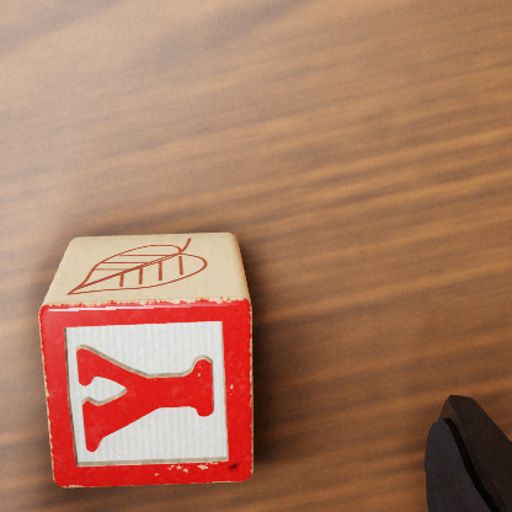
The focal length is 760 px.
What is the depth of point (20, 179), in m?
0.13
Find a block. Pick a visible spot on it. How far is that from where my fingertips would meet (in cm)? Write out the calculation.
Where the fingertips would meet: pixel (205, 423), depth ≈ 11.6 cm
Block: pixel (118, 405), depth ≈ 10.9 cm
Ahead = object depth - fingertip depth = 10.9 - 11.6 = -0.7 cm
Right of the fingertips ≈ -1.3 cm
Down from the fingertips ≈ -0.5 cm
Distance = √(ahead² + right² + down²) = √((-0.7)² + (-1.3)² + (-0.5)²) = 1.6 cm
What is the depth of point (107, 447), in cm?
11.2
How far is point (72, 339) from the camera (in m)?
0.11
